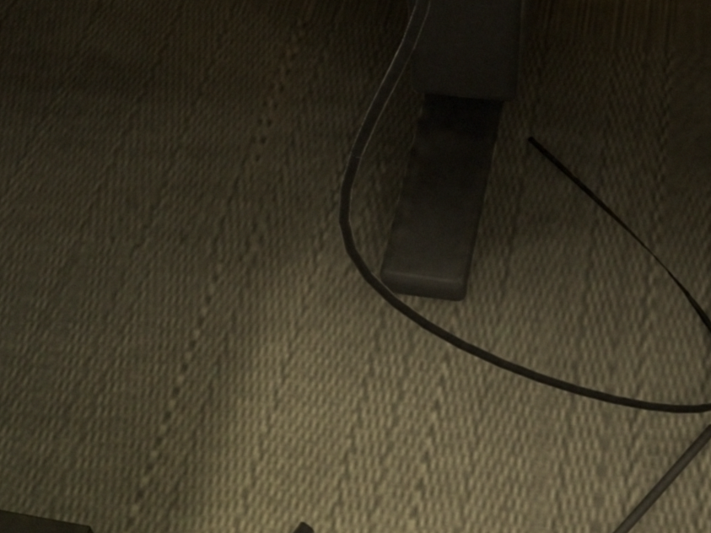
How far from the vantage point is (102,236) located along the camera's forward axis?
1335 millimetres

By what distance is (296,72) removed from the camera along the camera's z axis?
1475 millimetres

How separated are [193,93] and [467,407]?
1.775 feet

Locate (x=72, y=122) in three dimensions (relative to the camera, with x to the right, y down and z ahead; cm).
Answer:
(-33.3, -16.9, 144.8)

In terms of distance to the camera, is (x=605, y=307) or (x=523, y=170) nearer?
(x=605, y=307)

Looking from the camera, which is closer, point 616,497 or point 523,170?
point 616,497

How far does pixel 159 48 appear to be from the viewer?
4.981 ft

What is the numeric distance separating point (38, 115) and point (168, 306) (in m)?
0.344

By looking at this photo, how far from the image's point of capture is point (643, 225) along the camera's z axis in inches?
50.96

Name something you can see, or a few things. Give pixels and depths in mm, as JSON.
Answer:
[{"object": "black cable", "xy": [424, 1], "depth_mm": 604}]

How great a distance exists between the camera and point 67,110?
1461 millimetres

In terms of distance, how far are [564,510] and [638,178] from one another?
0.411 metres

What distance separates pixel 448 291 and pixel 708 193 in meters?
0.314

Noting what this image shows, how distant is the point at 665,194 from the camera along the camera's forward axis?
1319mm

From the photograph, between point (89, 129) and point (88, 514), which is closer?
point (88, 514)

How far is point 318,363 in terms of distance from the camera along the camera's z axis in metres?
1.214

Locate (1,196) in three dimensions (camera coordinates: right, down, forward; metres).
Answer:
(-0.399, -0.078, 1.382)

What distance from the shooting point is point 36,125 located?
4.755ft
